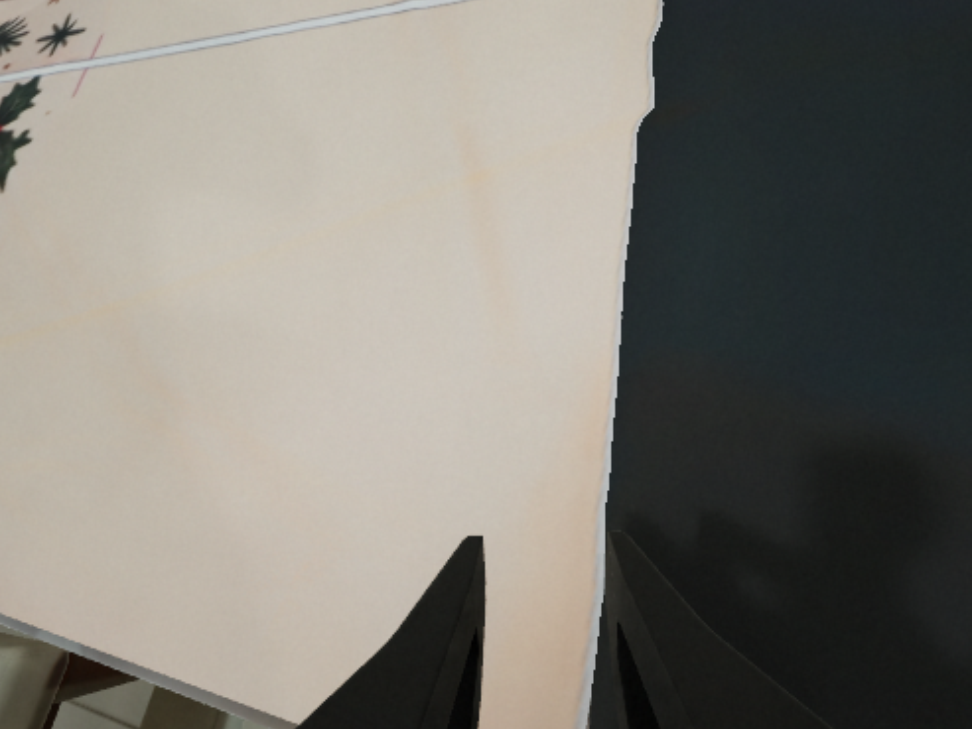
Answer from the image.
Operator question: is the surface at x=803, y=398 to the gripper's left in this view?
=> no
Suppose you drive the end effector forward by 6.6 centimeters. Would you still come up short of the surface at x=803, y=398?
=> yes
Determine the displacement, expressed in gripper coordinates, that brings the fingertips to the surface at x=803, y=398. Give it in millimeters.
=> 89 millimeters right, 19 millimeters down, 88 millimeters forward
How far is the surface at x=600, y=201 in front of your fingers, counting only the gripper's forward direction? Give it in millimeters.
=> 168 millimeters
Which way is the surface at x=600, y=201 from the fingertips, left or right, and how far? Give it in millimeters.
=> 27 millimeters right
